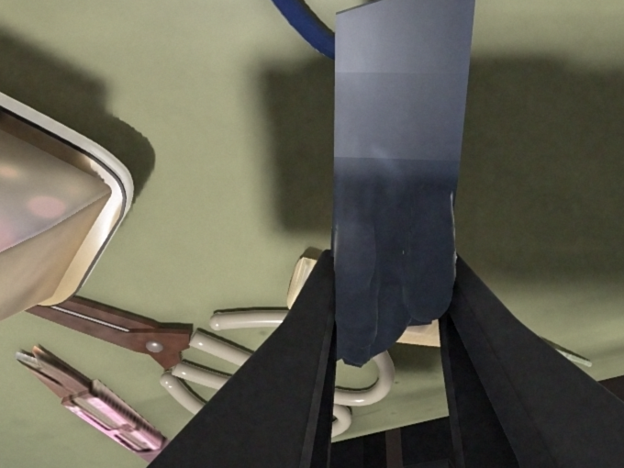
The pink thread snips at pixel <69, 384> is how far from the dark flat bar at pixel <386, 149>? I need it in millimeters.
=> roughly 248 mm
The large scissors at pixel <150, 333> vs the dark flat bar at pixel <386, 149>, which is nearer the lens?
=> The dark flat bar is nearer the lens.
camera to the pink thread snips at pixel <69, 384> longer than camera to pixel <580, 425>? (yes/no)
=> Yes
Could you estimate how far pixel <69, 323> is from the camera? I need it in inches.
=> Pixel <69, 323> sits about 9.9 in away.
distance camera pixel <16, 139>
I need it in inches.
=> Approximately 6.4 in.
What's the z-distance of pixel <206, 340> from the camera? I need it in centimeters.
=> Close to 25.8 cm.
